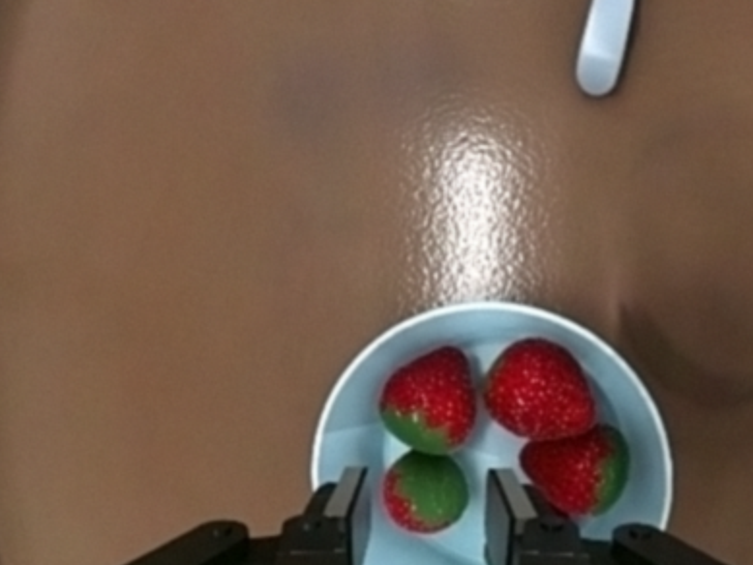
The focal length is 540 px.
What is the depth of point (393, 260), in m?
0.216
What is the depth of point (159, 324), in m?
0.253
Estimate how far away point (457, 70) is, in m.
0.201
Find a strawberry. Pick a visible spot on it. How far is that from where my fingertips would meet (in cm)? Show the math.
Where the fingertips would meet: at (428, 507), depth ≈ 14.8 cm
Strawberry: at (421, 480), depth ≈ 18.5 cm
Ahead = object depth - fingertip depth = 18.5 - 14.8 = 3.7 cm
Right of the fingertips ≈ -0.1 cm
Down from the fingertips ≈ 0.1 cm
Total distance = √(ahead² + right² + down²) = √(3.7² + (-0.1)² + 0.1²) = 3.7 cm
